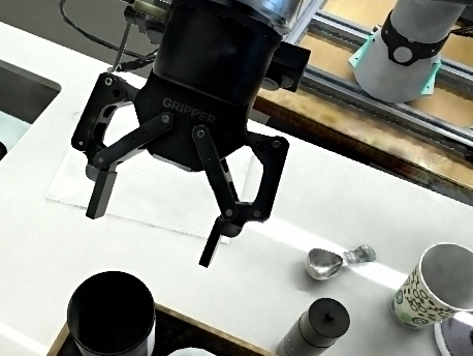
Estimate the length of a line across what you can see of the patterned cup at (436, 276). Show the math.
Actual span ≈ 8.6 cm
Edges: (428, 247), (449, 317)
Span in the image = √((449 − 428)² + (317 − 247)²) = 73 px
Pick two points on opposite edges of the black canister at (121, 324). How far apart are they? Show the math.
Actual span ≈ 6.1 cm
Edges: (68, 324), (154, 324)
Span in the image = 154 − 68 = 86 px
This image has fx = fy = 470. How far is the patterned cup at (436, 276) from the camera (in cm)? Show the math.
Depth = focal length × actual span ÷ span in the image = 470 × 8.6 ÷ 73 = 55.4 cm
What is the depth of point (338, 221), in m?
0.712
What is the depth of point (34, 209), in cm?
69.8
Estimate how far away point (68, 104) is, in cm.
80.4
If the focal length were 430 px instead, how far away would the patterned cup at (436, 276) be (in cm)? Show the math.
Depth = focal length × actual span ÷ span in the image = 430 × 8.6 ÷ 73 = 50.7 cm
